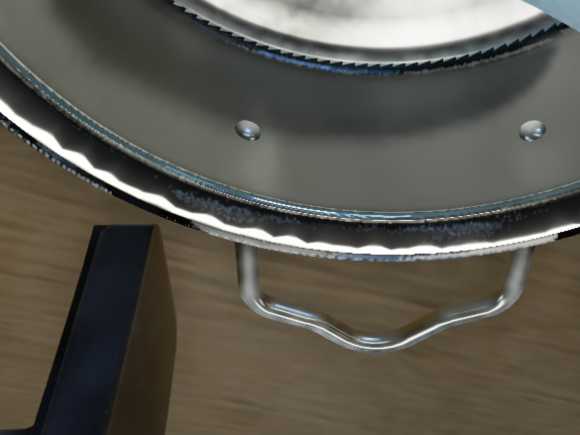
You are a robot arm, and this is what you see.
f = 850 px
What's the distance from my viewpoint to the spot at [276, 335], in millimetres?
Along the camera's viewing axis, the spot at [276, 335] is 154 millimetres out.
whats closer to the camera the spot at [216, 375] or the spot at [81, 277]
Of the two, the spot at [216, 375] and the spot at [81, 277], the one nearest the camera is the spot at [81, 277].
How far apart are the spot at [276, 335] and the spot at [543, 266] in real space, point to point, in millimetres?
The actual distance between the spot at [276, 335] and the spot at [543, 266] is close to 49 millimetres.
Of the spot at [534, 230] and the spot at [543, 266], which has the smaller depth?
When the spot at [534, 230] and the spot at [543, 266] are compared by distance to the camera, the closer is the spot at [534, 230].
